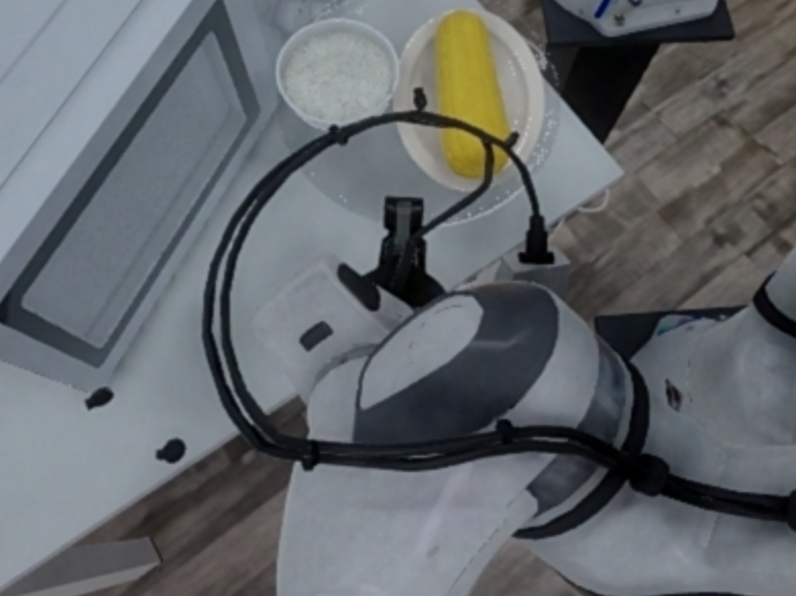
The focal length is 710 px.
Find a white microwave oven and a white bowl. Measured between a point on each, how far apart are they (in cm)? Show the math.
White microwave oven: pixel (94, 86), depth ≈ 50.7 cm
White bowl: pixel (355, 27), depth ≈ 59.6 cm
Offset across the image ≈ 18.8 cm
Depth offset = 59.6 - 50.7 = 8.9 cm
Total distance = sqrt(offset across the image^2 + depth offset^2) = sqrt(18.8^2 + 8.9^2) = 20.8 cm
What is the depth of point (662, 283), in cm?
155.2
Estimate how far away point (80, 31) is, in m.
0.522
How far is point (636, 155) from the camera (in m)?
1.671
